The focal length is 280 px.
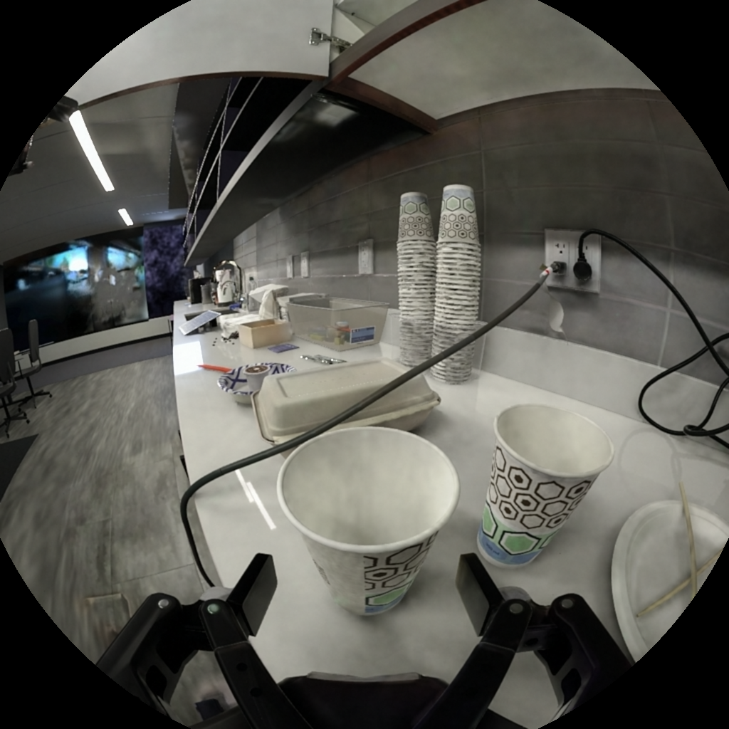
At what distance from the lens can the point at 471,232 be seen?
17.48 inches

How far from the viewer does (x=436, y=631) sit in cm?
11.7

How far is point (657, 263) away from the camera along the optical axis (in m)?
0.262

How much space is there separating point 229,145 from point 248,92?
0.332m

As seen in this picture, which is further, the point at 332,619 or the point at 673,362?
the point at 673,362

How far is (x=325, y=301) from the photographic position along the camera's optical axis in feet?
3.277

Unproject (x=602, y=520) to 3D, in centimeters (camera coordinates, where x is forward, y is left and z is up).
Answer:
(17.3, -23.7, -15.5)

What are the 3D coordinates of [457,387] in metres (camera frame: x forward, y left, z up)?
(0.510, -0.177, -0.044)

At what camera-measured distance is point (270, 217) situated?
1.439 m

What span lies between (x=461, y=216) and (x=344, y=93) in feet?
1.170

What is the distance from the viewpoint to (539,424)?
0.611 ft

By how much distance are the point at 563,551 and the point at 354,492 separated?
7.61 inches

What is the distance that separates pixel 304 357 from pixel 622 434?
0.700m

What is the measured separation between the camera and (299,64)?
28.1 cm

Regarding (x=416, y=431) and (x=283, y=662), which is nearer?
(x=283, y=662)

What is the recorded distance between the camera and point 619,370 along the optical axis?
1.150 feet

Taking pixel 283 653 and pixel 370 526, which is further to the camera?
pixel 370 526
